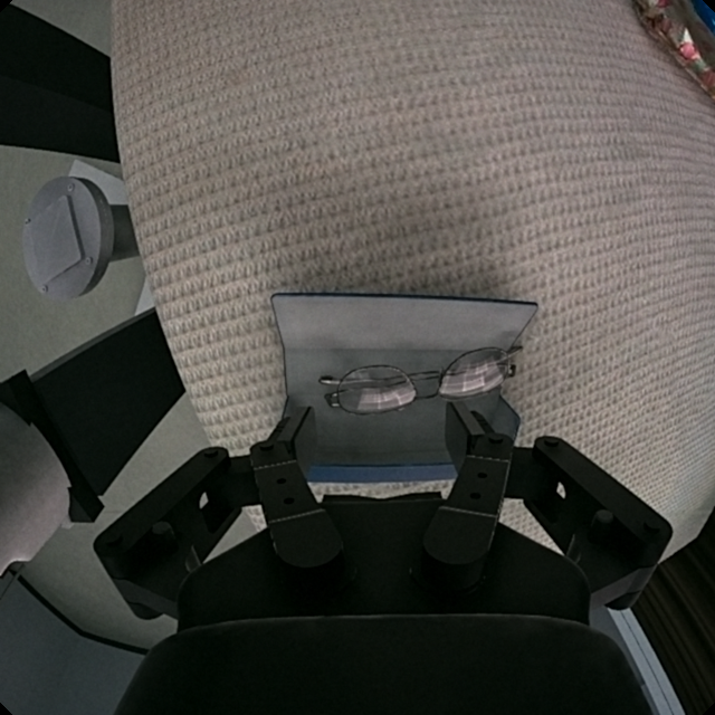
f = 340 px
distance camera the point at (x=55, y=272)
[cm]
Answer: 37.8
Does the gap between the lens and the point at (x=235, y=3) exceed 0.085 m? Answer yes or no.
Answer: Yes
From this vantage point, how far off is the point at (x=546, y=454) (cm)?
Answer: 9.1
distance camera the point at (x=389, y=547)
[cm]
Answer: 6.3
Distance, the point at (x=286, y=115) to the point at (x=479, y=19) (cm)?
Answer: 15.4
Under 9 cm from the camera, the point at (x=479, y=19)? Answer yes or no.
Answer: No
